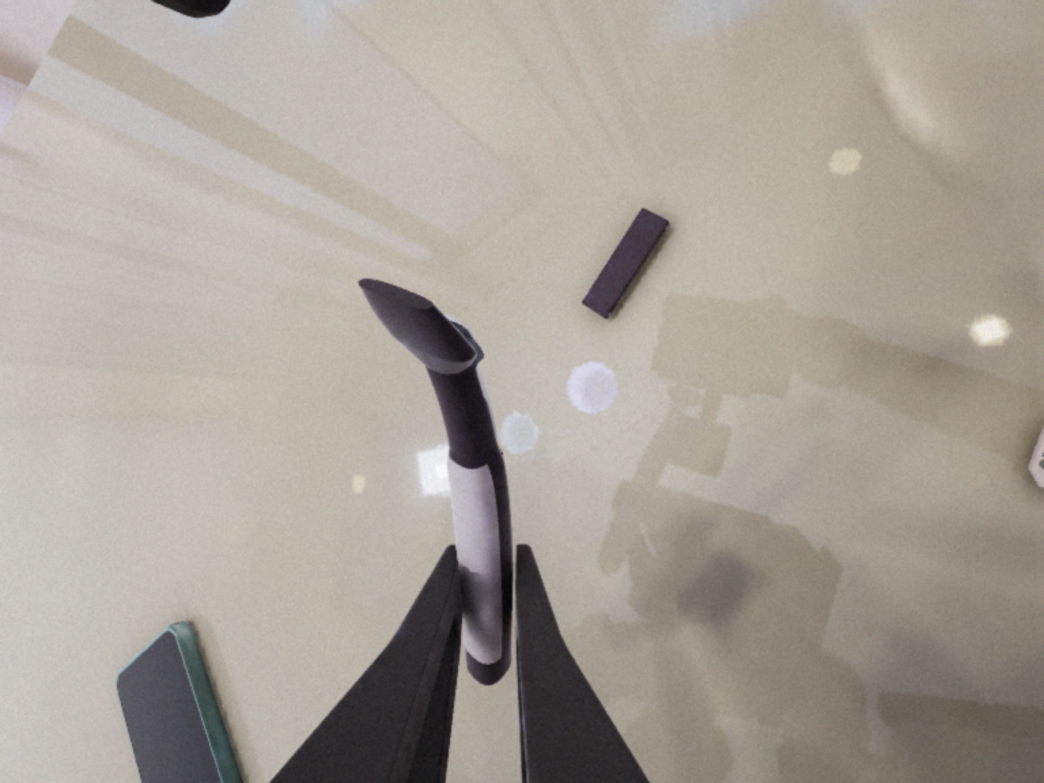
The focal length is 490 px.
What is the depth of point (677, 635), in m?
0.16
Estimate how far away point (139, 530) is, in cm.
32.0
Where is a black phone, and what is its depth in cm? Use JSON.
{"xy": [159, 681], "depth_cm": 28.3}
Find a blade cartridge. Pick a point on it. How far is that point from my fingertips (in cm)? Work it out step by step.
Where the fingertips would meet: at (489, 559), depth ≈ 12.3 cm
Blade cartridge: at (636, 256), depth ≈ 17.1 cm
Forward = object depth − fingertip depth = 17.1 − 12.3 = 4.8 cm
Right of the fingertips ≈ 4.8 cm
Down from the fingertips ≈ -8.9 cm
Distance = √(forward² + right² + down²) = √(4.8² + 4.8² + (-8.9)²) = 11.2 cm
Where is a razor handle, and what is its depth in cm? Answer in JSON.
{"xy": [473, 454], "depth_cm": 9.0}
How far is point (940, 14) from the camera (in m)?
0.14
